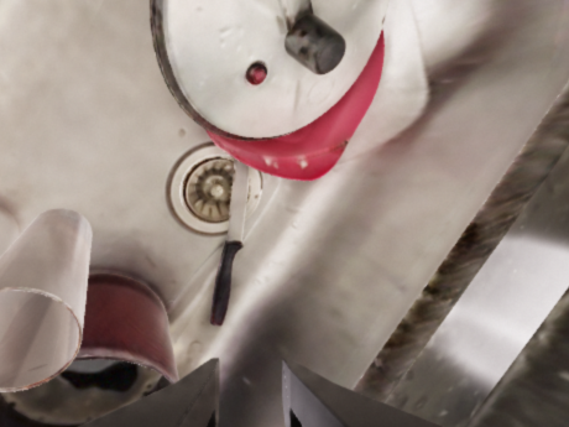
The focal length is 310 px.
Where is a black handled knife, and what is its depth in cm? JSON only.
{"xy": [241, 199], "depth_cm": 30.4}
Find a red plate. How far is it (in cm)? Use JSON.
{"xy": [322, 144], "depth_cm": 30.1}
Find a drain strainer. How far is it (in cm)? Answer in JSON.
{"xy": [217, 186], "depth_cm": 29.3}
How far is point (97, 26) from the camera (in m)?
0.235
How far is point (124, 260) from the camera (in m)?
0.290
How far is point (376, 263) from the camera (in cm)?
24.1
